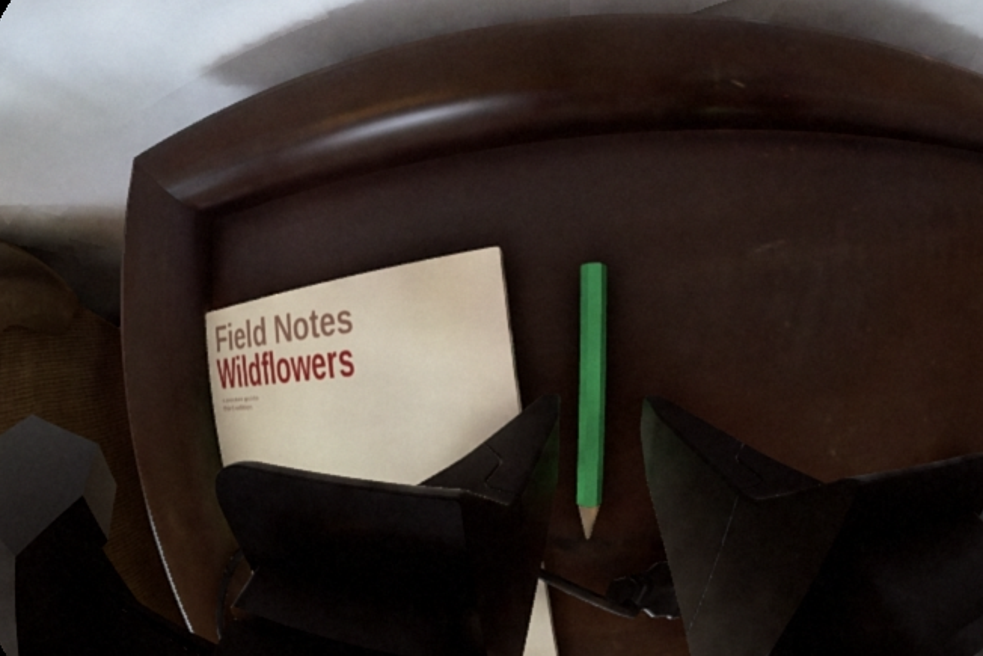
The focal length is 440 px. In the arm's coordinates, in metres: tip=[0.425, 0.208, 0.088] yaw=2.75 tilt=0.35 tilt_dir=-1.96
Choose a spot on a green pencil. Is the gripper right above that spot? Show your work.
Green pencil: pixel (590, 418)
Spot straight below the gripper: (594, 403)
Error right in the picture ~ -0.001 m
Error up in the picture ~ -0.005 m
Picture right, in the arm's axes = (cos(yaw), sin(yaw)) = (cos(2.75), sin(2.75)) = (-0.924, 0.382)
Picture up, in the arm's axes = (-sin(yaw), cos(yaw)) = (-0.382, -0.924)
Move = error right * picture right + error up * picture up = -0.001 * (-0.924, 0.382) + (-0.005) * (-0.382, -0.924) = (0.003, 0.004) m
Goal = tip + move = (0.425, 0.208) + (0.003, 0.004) = (0.428, 0.212) m
Distance to move = sqrt(0.003**2 + 0.004**2) = 0.005 m
Lined up (within 0.02 m)? 0.005 < 0.02, so yes
